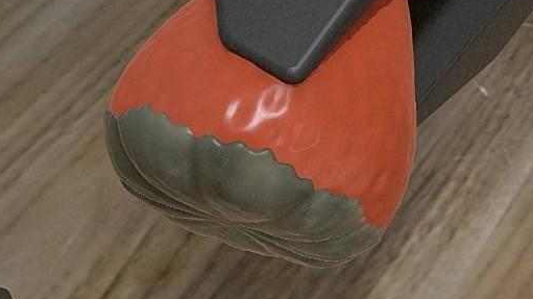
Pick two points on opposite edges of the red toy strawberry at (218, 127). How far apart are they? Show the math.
Real span ≈ 4.2 cm
Endpoints: (103, 135), (416, 116)
Span in pixels = √((416 − 103)² + (135 − 116)²) = 314 px
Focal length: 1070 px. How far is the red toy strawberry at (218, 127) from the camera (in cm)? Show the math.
Depth = focal length × real span ÷ span in pixels = 1070 × 4.2 ÷ 314 = 14.3 cm
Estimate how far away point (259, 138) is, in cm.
13.1
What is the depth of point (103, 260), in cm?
29.3
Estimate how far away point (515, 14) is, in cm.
20.3
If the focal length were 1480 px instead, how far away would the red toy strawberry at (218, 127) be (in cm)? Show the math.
Depth = focal length × real span ÷ span in pixels = 1480 × 4.2 ÷ 314 = 19.8 cm
